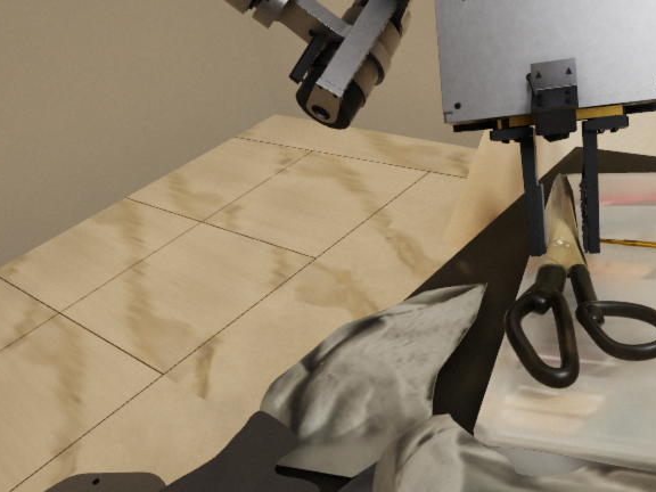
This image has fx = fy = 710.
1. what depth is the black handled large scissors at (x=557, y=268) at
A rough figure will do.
About 0.44 metres.
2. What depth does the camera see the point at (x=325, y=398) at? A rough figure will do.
Close to 0.47 metres.
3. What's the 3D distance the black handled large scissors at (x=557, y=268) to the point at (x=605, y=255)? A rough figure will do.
Best guess: 0.08 metres.
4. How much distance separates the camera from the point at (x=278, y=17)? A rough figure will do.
The depth is 0.69 metres.
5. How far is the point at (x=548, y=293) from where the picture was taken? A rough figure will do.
Looks like 0.42 metres.
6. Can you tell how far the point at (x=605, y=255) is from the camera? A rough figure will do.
The depth is 0.50 metres.
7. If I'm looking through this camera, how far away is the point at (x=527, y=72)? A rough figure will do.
About 0.45 metres from the camera.
